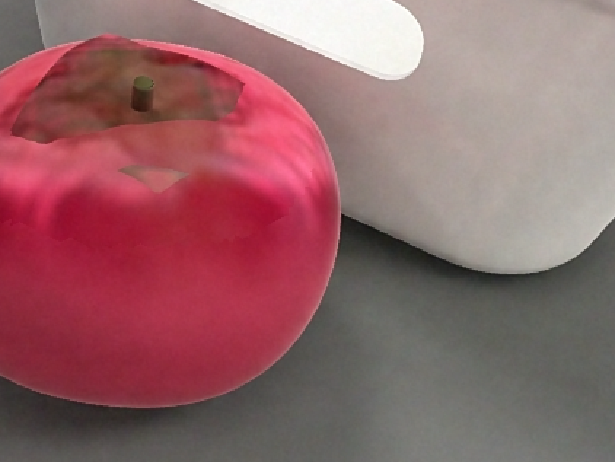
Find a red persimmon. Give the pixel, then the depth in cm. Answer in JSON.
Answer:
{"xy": [177, 158], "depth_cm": 15.4}

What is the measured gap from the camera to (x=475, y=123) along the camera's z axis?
19.4 centimetres

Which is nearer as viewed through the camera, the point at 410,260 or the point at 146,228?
the point at 146,228

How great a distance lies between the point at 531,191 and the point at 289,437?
0.078 metres

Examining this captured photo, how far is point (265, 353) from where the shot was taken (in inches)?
6.56

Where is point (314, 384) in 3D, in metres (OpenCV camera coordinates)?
(0.002, 0.035, 0.203)

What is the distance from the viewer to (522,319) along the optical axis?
0.742ft

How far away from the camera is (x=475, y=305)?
227mm

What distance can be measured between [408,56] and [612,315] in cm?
11.5

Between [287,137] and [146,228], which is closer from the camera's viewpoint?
[146,228]

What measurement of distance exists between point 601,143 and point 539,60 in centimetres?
2.6

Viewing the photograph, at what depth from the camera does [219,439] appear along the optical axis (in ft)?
0.620

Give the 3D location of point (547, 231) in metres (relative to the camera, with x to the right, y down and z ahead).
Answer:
(0.059, 0.000, 0.214)

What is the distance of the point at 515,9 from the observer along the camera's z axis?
169 mm

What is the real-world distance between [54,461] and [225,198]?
0.070 meters

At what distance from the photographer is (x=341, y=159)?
0.222 metres

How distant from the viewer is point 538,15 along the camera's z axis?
168 millimetres

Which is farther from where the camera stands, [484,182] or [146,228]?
[484,182]
